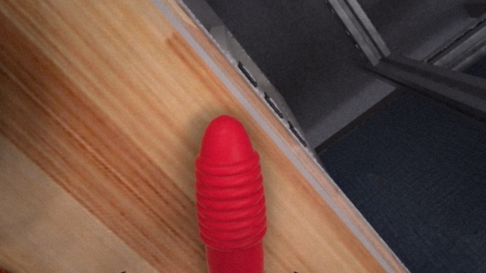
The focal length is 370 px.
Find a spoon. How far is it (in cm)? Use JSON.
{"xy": [234, 181], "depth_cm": 10.9}
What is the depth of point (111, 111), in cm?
12.2
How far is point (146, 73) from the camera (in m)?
0.118
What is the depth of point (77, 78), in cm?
11.9
